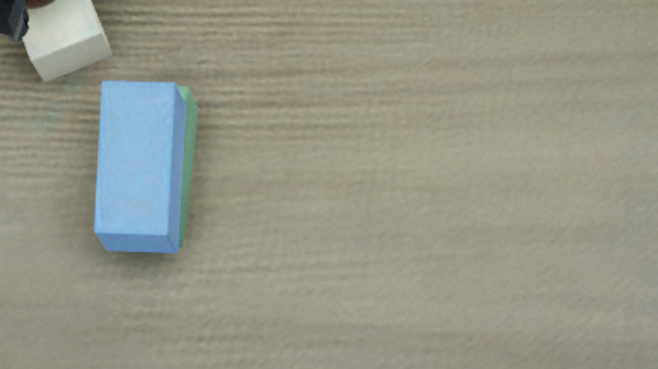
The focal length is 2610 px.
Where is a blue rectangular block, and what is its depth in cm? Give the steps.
Pixel: (136, 213)
Endpoints: (135, 251), (144, 82)
Apparent size = sqrt((144 - 135)^2 + (251 - 82)^2) = 169 px
Physical size: about 6.3 cm
Distance from the camera = focal length * physical size / apparent size = 2610 * 6.3 / 169 = 97.3 cm
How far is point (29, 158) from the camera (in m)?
1.029
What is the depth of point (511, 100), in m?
1.007
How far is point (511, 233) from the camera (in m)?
0.990
